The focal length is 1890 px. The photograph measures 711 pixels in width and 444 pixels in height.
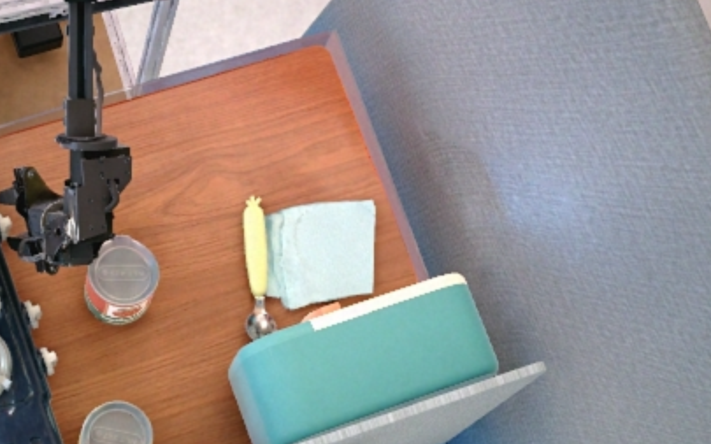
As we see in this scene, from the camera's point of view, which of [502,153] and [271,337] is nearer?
[271,337]

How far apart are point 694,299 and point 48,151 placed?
2.126 ft

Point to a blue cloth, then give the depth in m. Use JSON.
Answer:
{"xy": [318, 257], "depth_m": 1.884}

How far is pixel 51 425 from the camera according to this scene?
5.734 feet

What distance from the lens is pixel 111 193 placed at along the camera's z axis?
1606 millimetres

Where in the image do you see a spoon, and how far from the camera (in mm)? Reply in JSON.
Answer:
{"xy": [255, 325], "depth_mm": 1848}

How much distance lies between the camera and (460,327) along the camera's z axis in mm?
1734

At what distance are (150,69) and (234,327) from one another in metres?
0.530

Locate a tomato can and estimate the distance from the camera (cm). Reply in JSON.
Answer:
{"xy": [118, 260], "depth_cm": 177.0}

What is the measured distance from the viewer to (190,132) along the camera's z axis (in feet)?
6.238

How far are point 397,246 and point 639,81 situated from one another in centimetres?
29.0

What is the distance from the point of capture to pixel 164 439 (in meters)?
1.808

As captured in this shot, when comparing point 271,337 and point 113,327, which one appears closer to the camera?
point 271,337

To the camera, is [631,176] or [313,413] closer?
[313,413]

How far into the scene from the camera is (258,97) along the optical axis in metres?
1.926

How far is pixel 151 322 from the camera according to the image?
6.031 feet

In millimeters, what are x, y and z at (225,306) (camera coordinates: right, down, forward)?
(-128, 83, 1857)

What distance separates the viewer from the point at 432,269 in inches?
79.28

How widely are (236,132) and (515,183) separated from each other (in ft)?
0.939

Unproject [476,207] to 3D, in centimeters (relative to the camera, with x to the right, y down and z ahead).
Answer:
(12.3, -1.4, 192.9)
